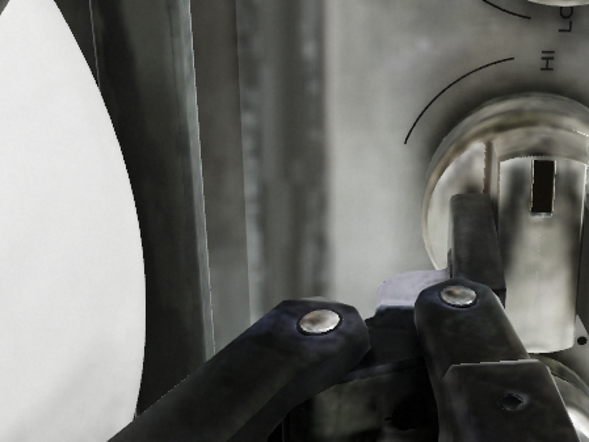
(1) How far into the scene is the spot at pixel (297, 353), counting from the camera?
1. 0.199 metres 2. 0.114 metres
Solution: 2
(2) Which is more close to camera, the spot at pixel (472, 179) or the spot at pixel (215, 243)?
1. the spot at pixel (472, 179) 2. the spot at pixel (215, 243)
Solution: 1
(3) distance from camera to the spot at pixel (576, 312)?
1. 0.043 metres 2. 0.159 metres 3. 0.103 metres 4. 0.067 metres
Solution: 2
